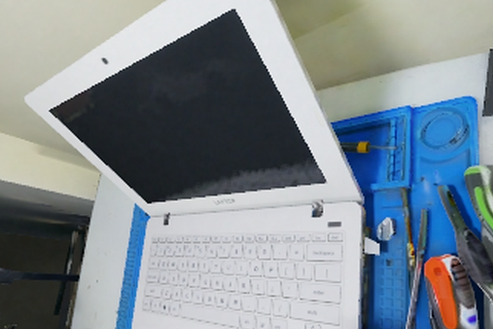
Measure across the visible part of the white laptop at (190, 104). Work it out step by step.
Actual span ≈ 18.4 cm
Edges: (134, 21), (261, 208)
Span in the image = √((261 - 134)² + (208 - 21)²) = 226 px
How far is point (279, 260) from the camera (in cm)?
31.1
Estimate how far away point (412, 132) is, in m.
0.283
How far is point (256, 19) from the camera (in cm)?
19.1
